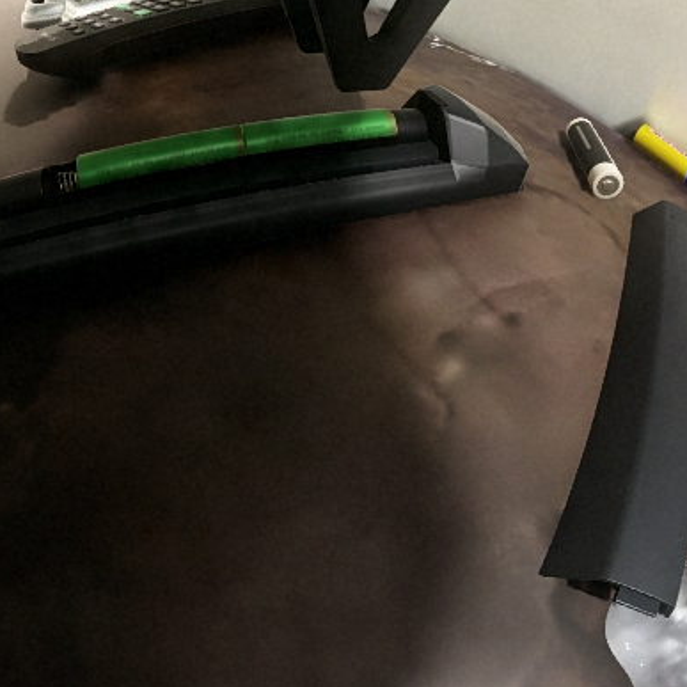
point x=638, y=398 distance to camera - 9.5 centimeters
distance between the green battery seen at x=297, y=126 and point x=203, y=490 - 9.9 centimeters
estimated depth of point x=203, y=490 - 8.6 centimeters
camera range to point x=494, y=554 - 8.3 centimeters
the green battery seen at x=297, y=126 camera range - 12.1 centimeters
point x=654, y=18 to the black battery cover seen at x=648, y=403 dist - 20.4 centimeters
